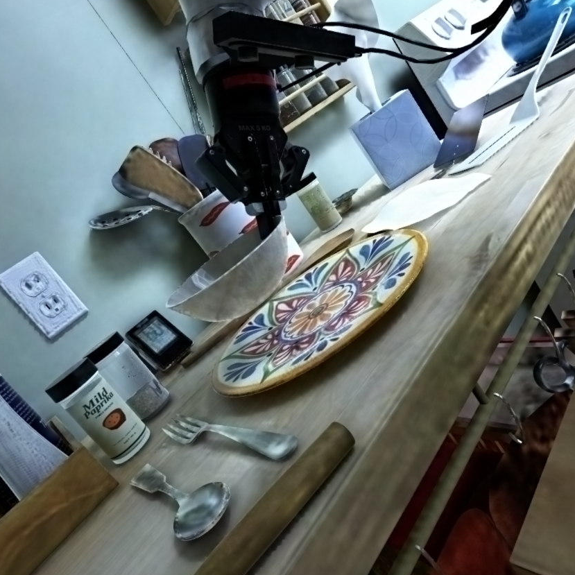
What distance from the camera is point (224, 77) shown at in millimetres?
433

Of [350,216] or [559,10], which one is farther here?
[559,10]

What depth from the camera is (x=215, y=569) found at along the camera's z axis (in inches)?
8.83

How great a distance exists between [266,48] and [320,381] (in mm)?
294

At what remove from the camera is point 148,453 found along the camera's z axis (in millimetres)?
457

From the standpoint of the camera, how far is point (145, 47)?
78.8 centimetres

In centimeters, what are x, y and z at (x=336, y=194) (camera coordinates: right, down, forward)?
(11.1, -21.0, 98.8)

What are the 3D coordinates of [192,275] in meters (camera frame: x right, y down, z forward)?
(-0.104, -0.014, 0.488)

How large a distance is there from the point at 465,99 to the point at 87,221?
2.999 feet

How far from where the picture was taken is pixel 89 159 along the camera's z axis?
71.5cm

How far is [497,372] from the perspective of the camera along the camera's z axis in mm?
398

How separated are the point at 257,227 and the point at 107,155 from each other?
15.53 inches

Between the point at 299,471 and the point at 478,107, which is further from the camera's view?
the point at 478,107

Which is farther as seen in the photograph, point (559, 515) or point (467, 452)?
point (467, 452)

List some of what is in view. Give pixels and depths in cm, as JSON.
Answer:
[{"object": "spoon", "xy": [197, 515], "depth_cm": 30.7}, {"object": "wooden tray", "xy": [53, 503], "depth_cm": 40.6}, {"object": "white bowl", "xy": [243, 282], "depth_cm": 38.0}, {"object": "spice jar", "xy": [109, 414], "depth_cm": 46.7}, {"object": "colorful floral plate", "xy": [357, 289], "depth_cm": 45.9}]

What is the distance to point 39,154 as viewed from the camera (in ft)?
2.22

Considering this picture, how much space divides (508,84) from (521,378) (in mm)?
626

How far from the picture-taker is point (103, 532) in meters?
0.38
